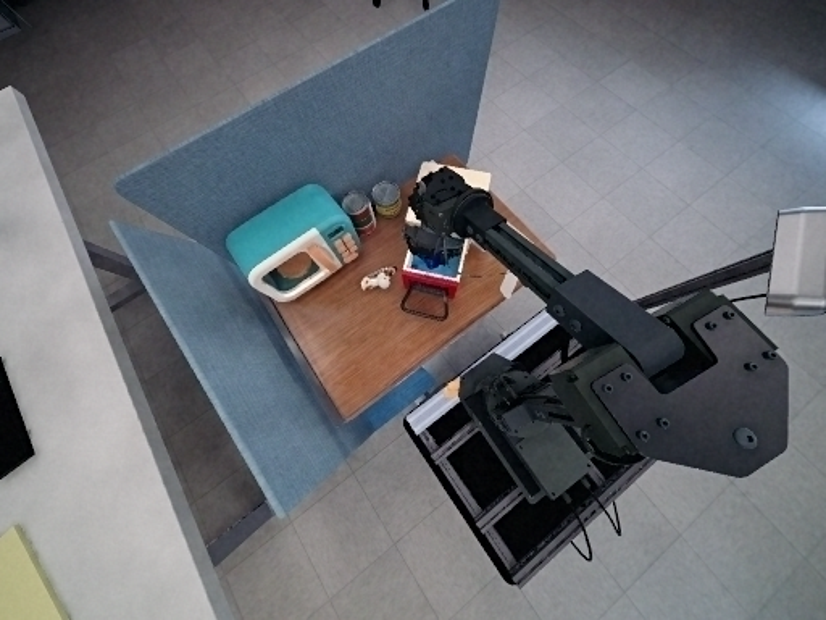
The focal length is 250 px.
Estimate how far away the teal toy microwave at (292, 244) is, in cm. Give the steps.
Actual size ≈ 20.9 cm
Endpoints: (245, 277), (343, 211)
Apparent size = √((343 - 245)² + (277 - 211)²) = 118 px
Distance from the camera = focal length · actual size / apparent size = 250 · 20.9 / 118 = 44.3 cm
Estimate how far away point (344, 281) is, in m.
0.583
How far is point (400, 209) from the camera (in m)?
0.622
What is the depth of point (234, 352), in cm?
46.9
